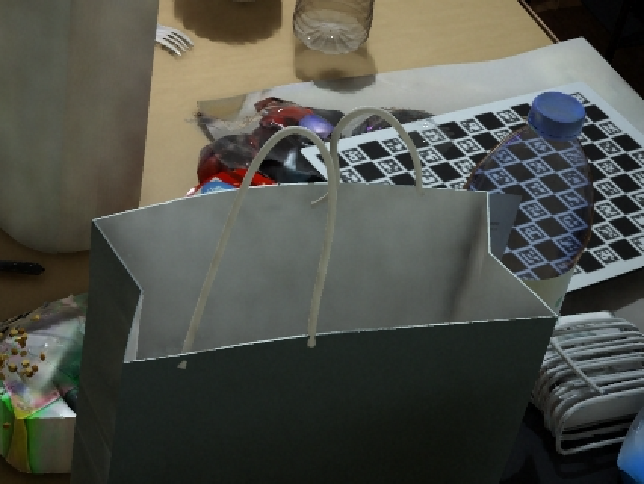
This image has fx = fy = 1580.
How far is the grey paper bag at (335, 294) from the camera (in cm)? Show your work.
Actual span ≈ 22.6 cm
Edges: (87, 294), (534, 294)
Span in pixels = 534 − 87 = 447 px
Depth = focal length × actual span / span in pixels = 1580 × 22.6 / 447 = 79.9 cm
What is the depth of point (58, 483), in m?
0.991
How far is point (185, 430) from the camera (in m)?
0.762
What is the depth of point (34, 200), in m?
1.112
